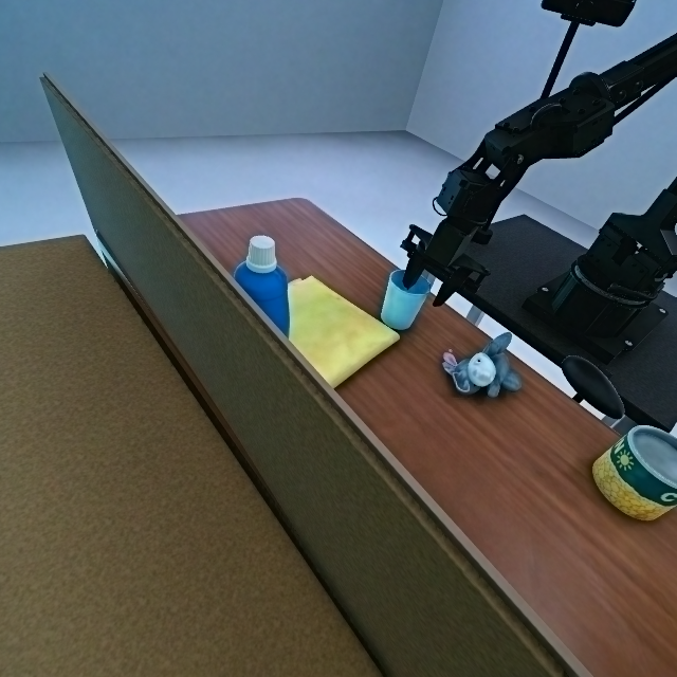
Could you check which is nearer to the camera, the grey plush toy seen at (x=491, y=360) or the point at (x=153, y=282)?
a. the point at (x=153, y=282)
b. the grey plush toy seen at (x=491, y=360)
a
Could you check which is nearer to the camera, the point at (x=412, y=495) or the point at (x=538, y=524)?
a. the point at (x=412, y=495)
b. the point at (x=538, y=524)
a
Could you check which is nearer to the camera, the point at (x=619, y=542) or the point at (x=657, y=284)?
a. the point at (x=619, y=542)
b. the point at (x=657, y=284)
a
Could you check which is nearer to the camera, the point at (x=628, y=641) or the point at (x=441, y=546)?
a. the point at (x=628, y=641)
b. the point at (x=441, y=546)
b
